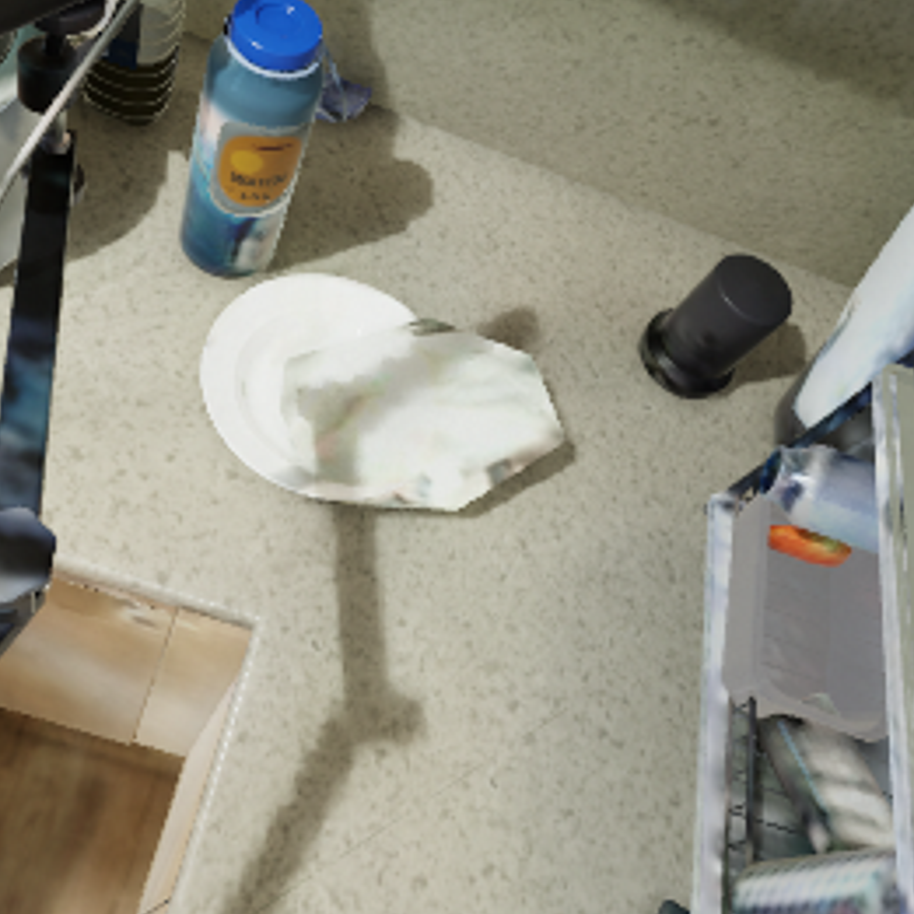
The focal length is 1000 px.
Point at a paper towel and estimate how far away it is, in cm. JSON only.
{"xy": [397, 383], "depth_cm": 89.2}
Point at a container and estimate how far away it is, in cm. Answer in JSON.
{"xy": [817, 506], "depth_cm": 79.2}
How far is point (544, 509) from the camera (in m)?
0.931
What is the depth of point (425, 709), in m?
0.806
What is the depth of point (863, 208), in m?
1.106
